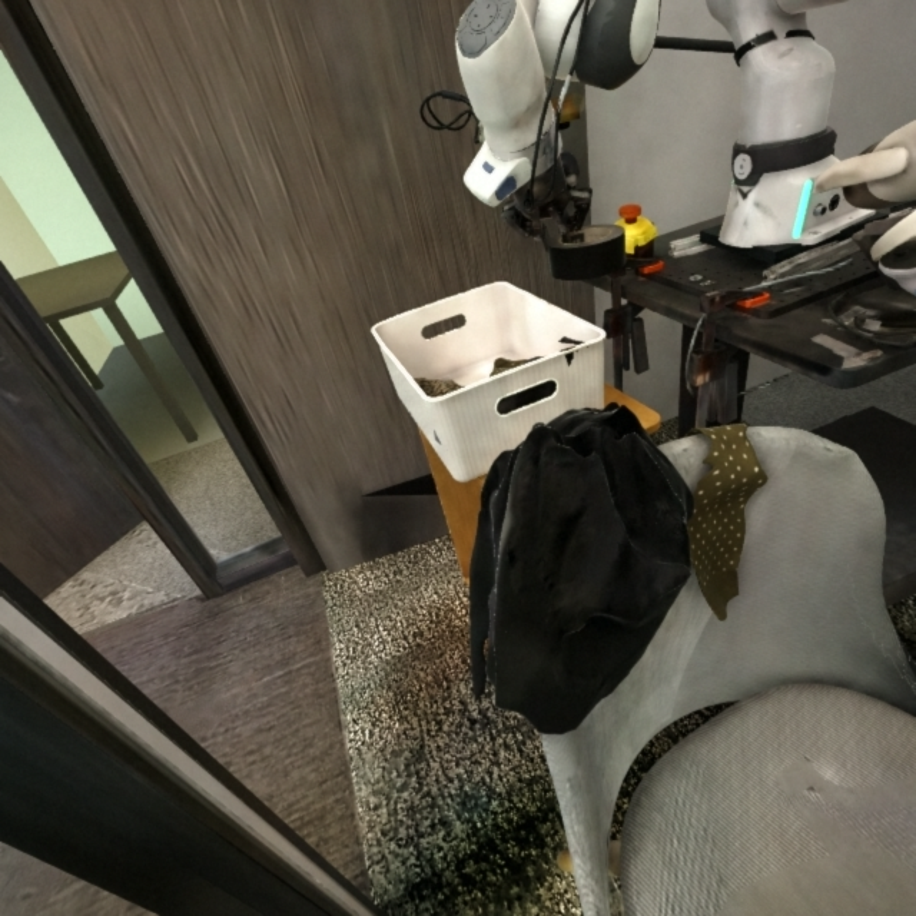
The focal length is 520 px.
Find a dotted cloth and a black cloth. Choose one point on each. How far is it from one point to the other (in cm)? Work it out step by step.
Dotted cloth: pixel (730, 483), depth ~ 54.7 cm
Black cloth: pixel (597, 568), depth ~ 42.2 cm
Offset across the image ~ 18.5 cm
Depth offset = 54.7 - 42.2 = 12.5 cm
Straight-line distance = sqrt(offset across the image**2 + depth offset**2) = sqrt(18.5**2 + 12.5**2) = 22.3 cm
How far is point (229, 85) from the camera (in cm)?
94.0
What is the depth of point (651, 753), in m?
1.068
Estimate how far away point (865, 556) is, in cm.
58.5
